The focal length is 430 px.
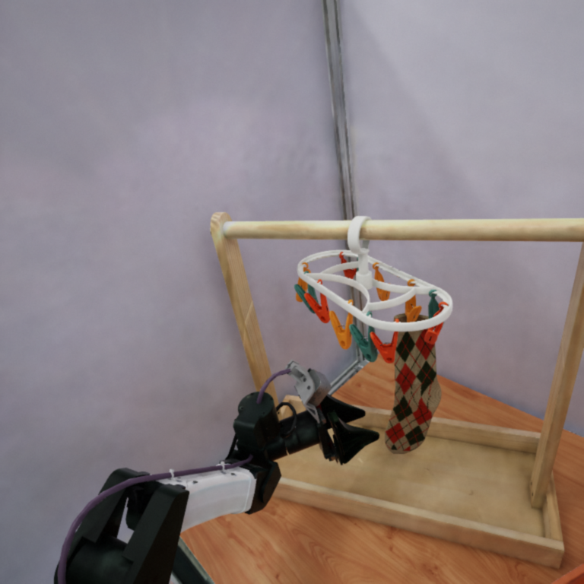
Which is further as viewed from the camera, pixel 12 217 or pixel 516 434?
pixel 516 434

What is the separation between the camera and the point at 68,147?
59.1 cm

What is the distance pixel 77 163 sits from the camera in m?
0.605

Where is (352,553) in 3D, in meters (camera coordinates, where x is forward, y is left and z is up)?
(0.772, -0.109, -0.473)

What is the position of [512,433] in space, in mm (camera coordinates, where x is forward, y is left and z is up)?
(874, -450, -289)

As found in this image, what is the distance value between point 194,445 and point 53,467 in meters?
0.280

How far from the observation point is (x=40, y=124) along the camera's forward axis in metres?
0.562

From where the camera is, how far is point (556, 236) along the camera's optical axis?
51.6cm

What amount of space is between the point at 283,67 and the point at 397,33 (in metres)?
0.222

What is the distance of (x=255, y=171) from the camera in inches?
32.79

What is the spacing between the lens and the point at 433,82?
0.797 metres

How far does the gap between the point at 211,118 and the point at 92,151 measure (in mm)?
216

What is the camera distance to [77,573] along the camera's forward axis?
1.344ft

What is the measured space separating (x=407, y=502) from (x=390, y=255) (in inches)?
21.68

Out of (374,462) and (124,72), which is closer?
(124,72)

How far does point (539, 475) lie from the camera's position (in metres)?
0.734

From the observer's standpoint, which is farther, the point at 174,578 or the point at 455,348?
the point at 455,348
